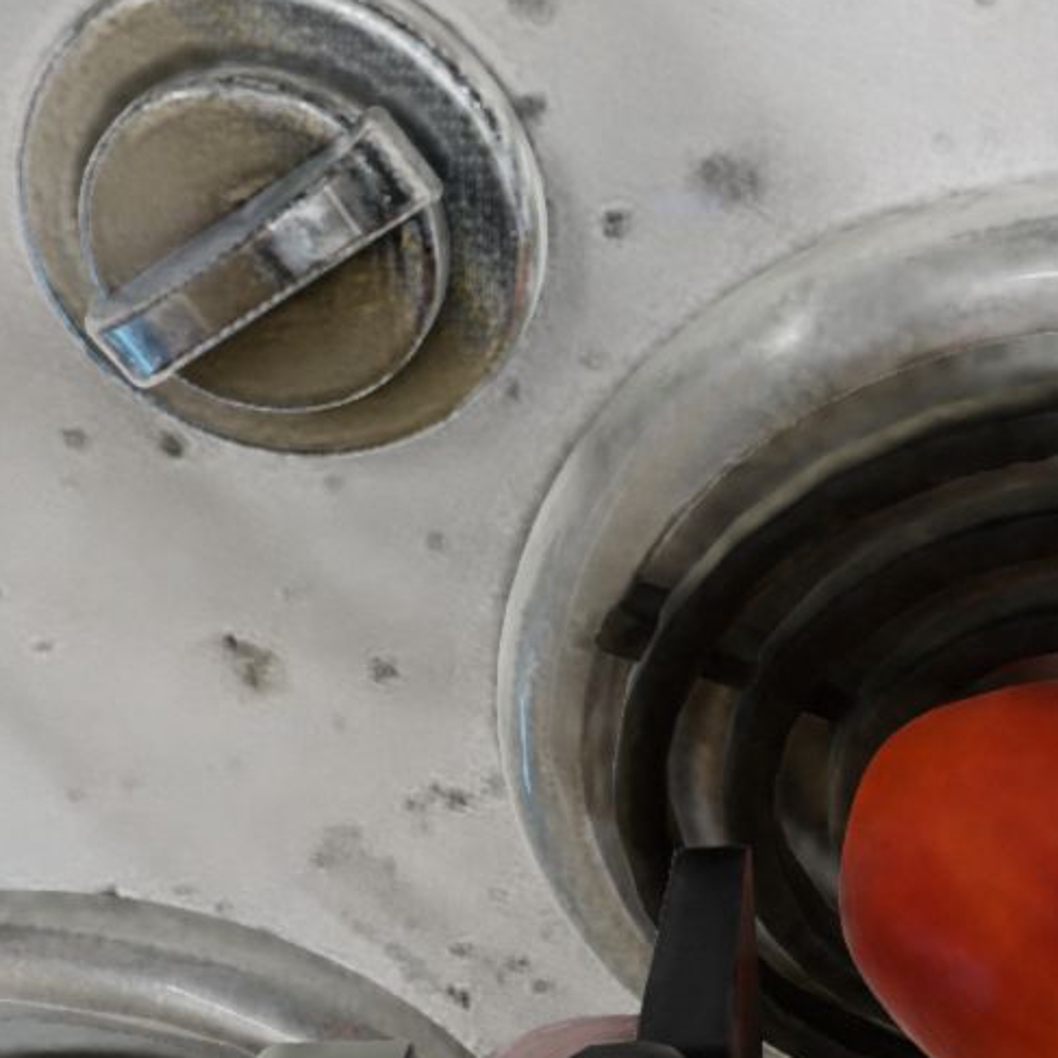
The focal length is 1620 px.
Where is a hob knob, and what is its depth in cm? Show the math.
Location: (307, 218)
Edge pixels: (80, 236), (449, 236)
Apparent span = 449 - 80 = 369 px
Actual span: about 3.5 cm
Depth = focal length * actual span / apparent span = 1620 * 3.5 / 369 = 15.4 cm
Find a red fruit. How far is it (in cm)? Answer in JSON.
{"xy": [983, 902], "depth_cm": 14.2}
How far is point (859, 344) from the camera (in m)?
0.159
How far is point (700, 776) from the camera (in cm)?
19.3
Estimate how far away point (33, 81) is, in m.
0.156
